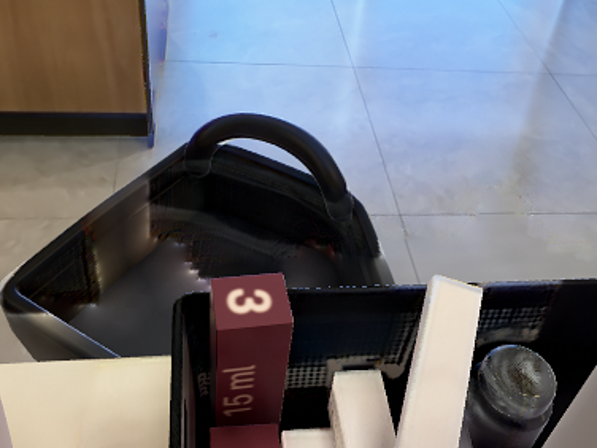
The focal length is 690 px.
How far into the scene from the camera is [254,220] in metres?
0.78

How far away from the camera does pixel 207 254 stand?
74.7 cm

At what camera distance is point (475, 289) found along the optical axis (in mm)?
258

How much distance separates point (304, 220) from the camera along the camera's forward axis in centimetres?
74.8

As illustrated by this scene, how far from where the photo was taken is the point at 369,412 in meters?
0.26

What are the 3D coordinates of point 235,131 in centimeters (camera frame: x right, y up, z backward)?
(-6.5, 9.6, -71.6)

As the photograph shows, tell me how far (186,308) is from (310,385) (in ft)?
0.24

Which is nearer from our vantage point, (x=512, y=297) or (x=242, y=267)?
(x=512, y=297)

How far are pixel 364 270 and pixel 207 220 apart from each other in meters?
0.21

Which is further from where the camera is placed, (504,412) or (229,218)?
(229,218)

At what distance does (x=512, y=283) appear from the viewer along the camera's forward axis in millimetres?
270

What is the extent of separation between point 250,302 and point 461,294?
0.268ft

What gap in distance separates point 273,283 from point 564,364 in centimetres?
15.4

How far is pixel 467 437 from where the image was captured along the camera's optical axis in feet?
0.86

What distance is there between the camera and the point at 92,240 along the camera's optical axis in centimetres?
65.9

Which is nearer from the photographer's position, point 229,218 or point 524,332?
point 524,332

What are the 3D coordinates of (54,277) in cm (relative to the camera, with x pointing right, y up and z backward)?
(-21.7, -4.7, -62.8)
